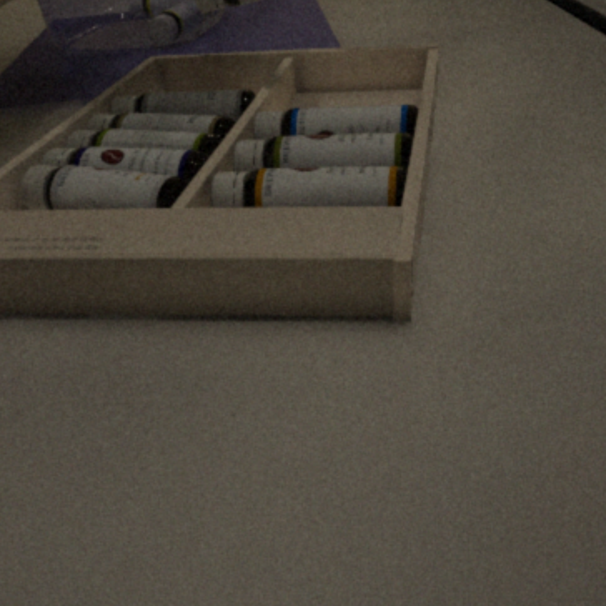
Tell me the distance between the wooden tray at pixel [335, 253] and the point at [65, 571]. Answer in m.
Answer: The wooden tray at pixel [335, 253] and the point at [65, 571] sit about 0.126 meters from each other.
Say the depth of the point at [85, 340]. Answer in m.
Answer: The estimated depth of the point at [85, 340] from the camera is 0.280 meters.
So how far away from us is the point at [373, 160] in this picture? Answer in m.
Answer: The point at [373, 160] has a depth from the camera of 0.356 meters.
